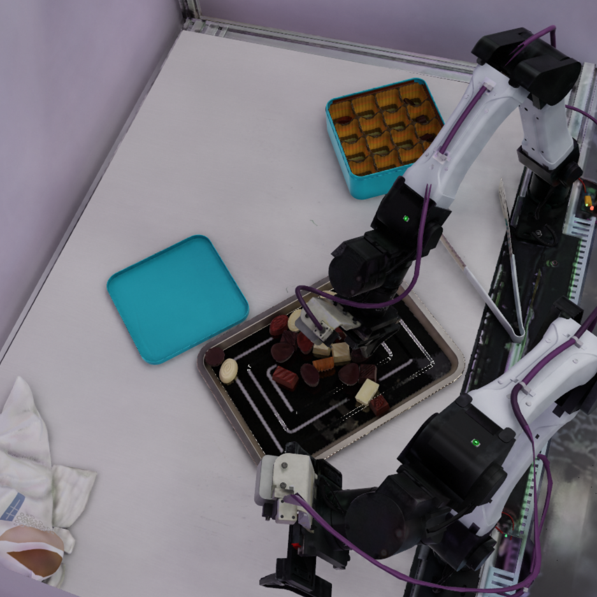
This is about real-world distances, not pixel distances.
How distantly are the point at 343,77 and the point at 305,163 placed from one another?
0.210m

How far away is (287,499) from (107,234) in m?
0.885

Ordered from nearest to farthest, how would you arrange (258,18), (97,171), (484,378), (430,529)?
(430,529) → (484,378) → (97,171) → (258,18)

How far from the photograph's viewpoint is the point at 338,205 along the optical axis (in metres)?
1.547

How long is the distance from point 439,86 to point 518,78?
58.0 centimetres

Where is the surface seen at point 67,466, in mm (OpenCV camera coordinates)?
(-339, 246, 1345)

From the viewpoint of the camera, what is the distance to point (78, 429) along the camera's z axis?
138.0cm

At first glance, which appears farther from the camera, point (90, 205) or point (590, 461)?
point (90, 205)

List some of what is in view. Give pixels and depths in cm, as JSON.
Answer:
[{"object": "blue box lid", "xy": [171, 287], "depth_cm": 149.1}]

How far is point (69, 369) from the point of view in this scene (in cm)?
143.3

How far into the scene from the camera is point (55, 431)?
1381 mm

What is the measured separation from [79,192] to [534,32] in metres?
0.870

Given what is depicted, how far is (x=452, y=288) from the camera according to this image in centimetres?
144.6

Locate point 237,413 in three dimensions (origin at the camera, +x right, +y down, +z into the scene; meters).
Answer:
(-0.090, 0.171, 1.366)

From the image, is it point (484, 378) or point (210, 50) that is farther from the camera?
point (210, 50)

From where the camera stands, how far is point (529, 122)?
1.274 m

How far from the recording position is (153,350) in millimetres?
1434

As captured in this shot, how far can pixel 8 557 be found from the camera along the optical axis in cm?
120.6
